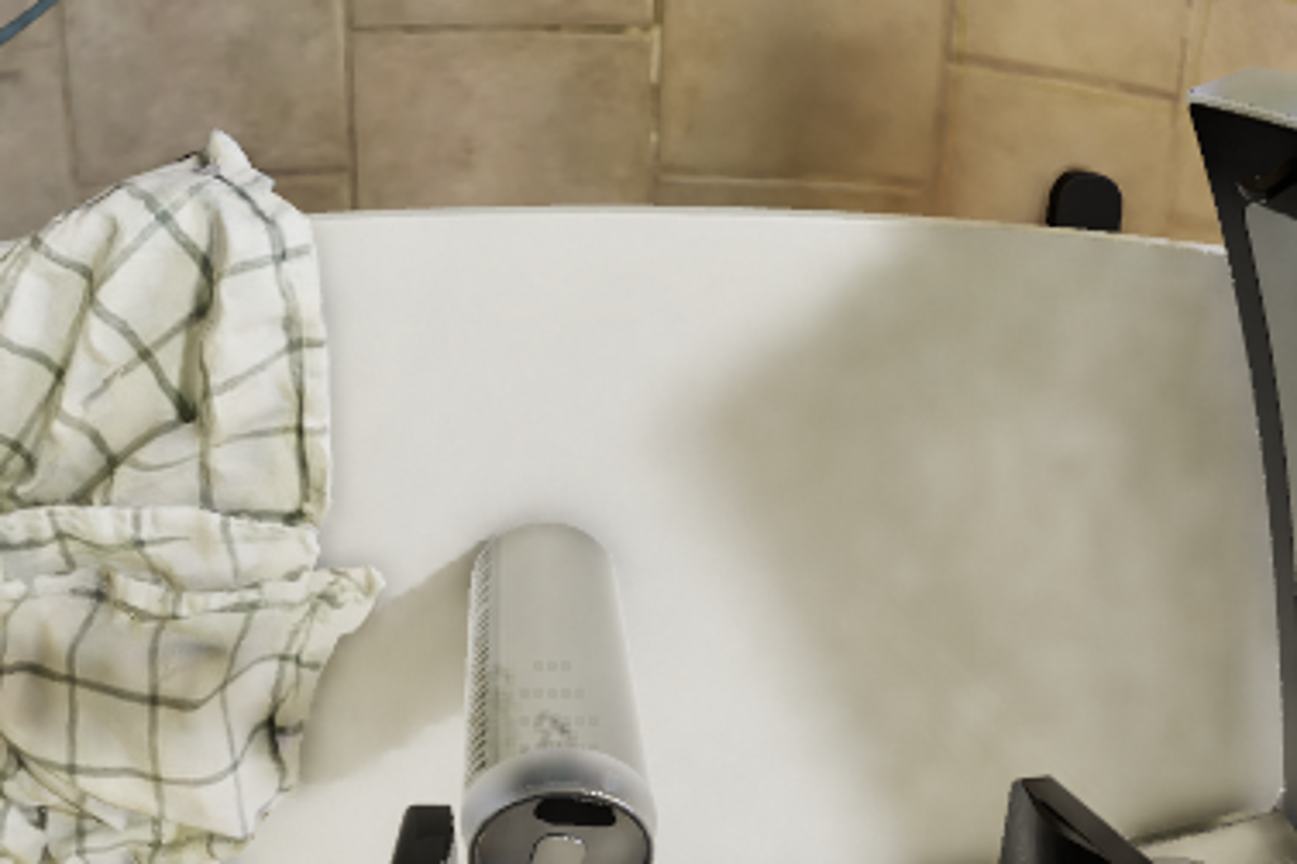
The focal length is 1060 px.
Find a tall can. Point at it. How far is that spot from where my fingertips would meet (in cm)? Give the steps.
Where the fingertips would meet: pixel (727, 818), depth ≈ 16.5 cm
Tall can: pixel (562, 803), depth ≈ 28.5 cm
Ahead = object depth - fingertip depth = 28.5 - 16.5 = 12.0 cm
Right of the fingertips ≈ -2.9 cm
Down from the fingertips ≈ 2.6 cm
Straight-line distance = √(ahead² + right² + down²) = √(12.0² + (-2.9)² + 2.6²) = 12.6 cm
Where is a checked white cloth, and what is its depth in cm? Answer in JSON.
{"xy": [153, 335], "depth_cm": 35.6}
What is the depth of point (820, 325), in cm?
37.5
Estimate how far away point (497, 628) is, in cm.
35.0
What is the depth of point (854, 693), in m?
0.464
